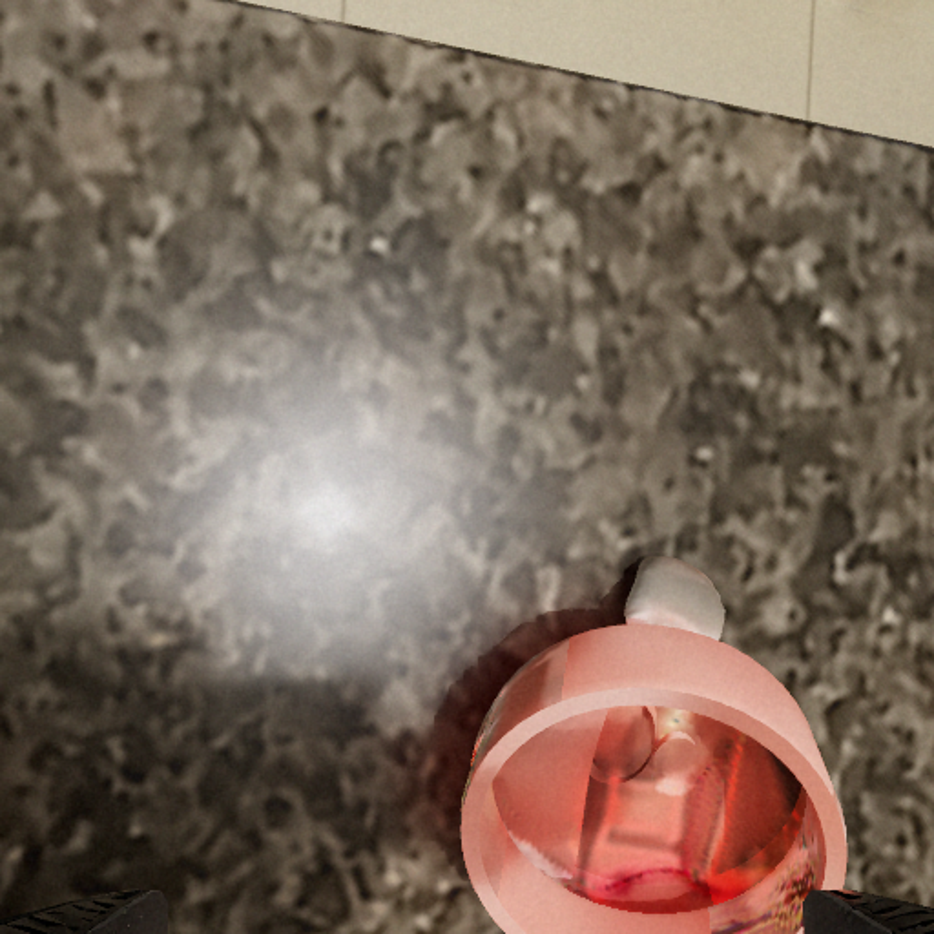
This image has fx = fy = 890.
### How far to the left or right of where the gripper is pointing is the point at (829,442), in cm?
right 10.5 cm

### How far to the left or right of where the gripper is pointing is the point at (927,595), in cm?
right 13.7 cm

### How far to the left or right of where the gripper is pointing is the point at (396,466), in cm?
left 2.1 cm

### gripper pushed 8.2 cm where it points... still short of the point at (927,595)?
yes

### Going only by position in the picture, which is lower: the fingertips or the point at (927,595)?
the fingertips

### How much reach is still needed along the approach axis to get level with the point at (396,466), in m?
~0.083 m

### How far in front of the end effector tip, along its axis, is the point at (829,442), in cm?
~11.2 cm

